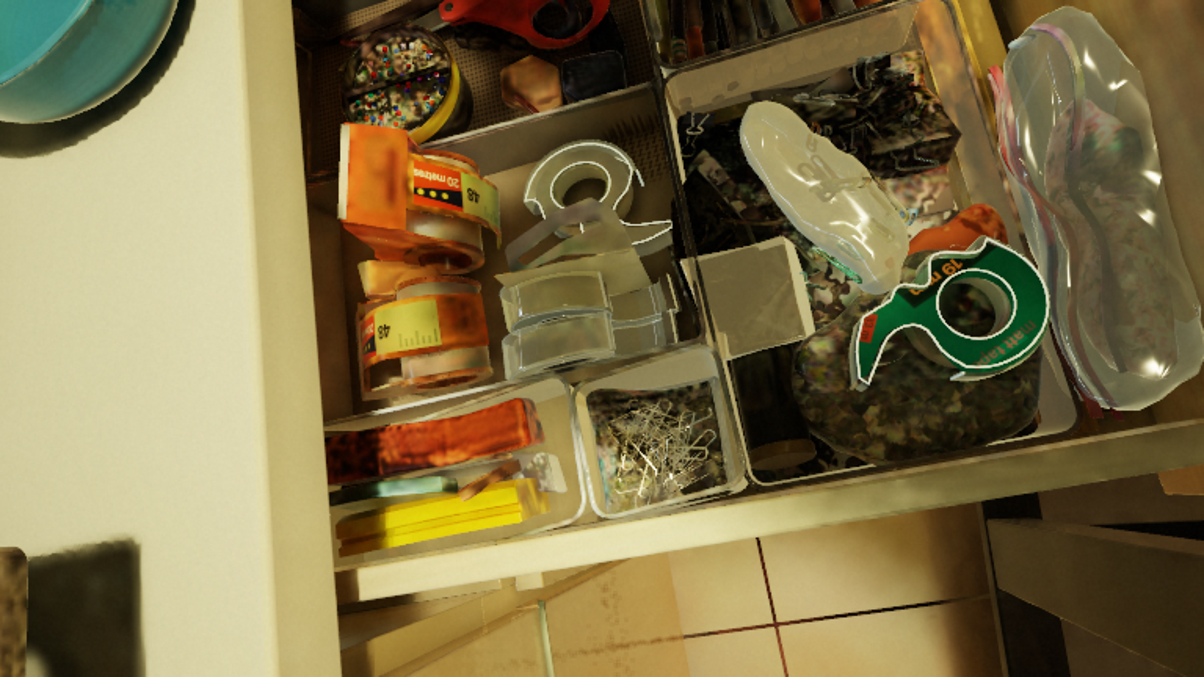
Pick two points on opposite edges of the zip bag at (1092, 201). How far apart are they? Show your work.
Actual span ≈ 17.4 cm
Endpoints: (1045, 15), (1145, 407)
Apparent span = √((1145 − 1045)² + (407 − 15)²) = 405 px
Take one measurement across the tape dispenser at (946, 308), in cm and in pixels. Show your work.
Actual span ≈ 5.8 cm
Endpoints: (941, 252), (953, 380)
Apparent span = √((953 − 941)² + (380 − 252)²) = 129 px
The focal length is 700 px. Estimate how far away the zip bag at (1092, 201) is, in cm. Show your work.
Depth = focal length × actual span ÷ apparent span = 700 × 17.4 ÷ 405 = 30.1 cm
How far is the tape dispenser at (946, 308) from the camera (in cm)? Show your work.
Depth = focal length × actual span ÷ apparent span = 700 × 5.8 ÷ 129 = 31.5 cm
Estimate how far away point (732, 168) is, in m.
0.408
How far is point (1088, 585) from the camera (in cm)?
60.5
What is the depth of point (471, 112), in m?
0.458
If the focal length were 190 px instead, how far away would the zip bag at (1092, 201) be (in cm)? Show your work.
Depth = focal length × actual span ÷ apparent span = 190 × 17.4 ÷ 405 = 8.2 cm
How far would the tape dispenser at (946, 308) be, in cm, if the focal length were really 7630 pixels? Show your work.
Depth = focal length × actual span ÷ apparent span = 7630 × 5.8 ÷ 129 = 343.1 cm
